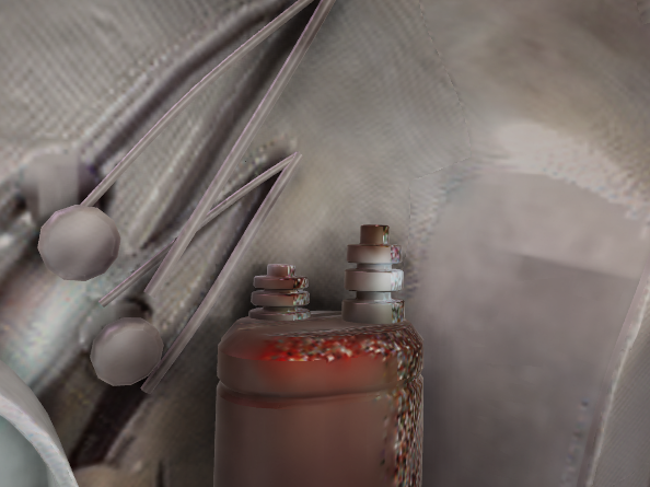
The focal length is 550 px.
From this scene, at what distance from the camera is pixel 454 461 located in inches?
6.78

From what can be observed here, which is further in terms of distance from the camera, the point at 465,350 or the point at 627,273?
the point at 465,350

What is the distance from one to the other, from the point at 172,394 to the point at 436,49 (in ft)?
0.437

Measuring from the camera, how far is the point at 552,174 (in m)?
0.164

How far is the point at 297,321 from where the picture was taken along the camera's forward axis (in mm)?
165

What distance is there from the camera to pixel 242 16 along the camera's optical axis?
0.161m

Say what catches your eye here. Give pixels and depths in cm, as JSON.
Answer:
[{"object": "reddish-brown solenoid", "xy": [315, 396], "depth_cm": 13.6}]

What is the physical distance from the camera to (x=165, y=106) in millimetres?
162

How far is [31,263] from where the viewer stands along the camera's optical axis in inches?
6.05

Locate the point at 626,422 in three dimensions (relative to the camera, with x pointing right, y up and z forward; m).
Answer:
(0.083, -0.049, 0.145)

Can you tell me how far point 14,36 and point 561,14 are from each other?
0.452 ft

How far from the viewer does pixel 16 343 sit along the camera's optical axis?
0.508ft

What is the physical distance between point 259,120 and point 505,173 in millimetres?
78

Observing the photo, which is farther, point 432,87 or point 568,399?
point 432,87

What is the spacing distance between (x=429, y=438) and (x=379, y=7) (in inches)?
5.33

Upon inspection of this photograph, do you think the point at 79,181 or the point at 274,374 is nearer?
the point at 274,374

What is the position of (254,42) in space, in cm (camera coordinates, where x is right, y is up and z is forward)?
(-1.9, 5.4, 15.3)

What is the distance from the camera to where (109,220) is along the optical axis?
0.146 m
